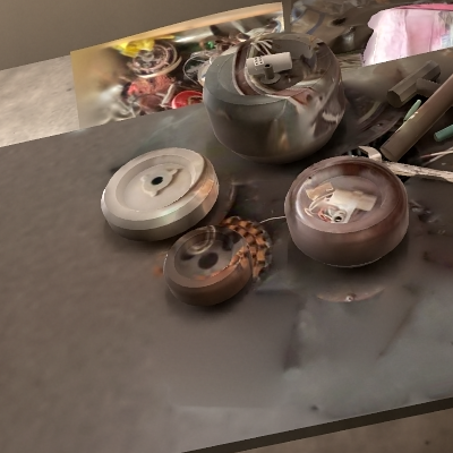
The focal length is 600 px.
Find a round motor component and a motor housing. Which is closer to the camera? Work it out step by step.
Round motor component: pixel (187, 271), depth ≈ 77.2 cm
Motor housing: pixel (298, 77), depth ≈ 93.5 cm
Depths: 77.2 < 93.5
Answer: round motor component
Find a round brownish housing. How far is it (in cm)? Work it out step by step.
Location: (330, 214)
Edges: (285, 216), (407, 207)
Size in the image = √((407 - 285)² + (216 - 207)²) = 122 px
Real size ≈ 15.5 cm
Depth = focal length × real size / size in the image = 600 × 15.5 / 122 = 76.2 cm
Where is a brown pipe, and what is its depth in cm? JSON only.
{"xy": [393, 153], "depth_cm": 88.4}
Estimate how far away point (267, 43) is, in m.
0.987
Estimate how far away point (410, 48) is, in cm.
197.4
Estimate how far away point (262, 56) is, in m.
0.993
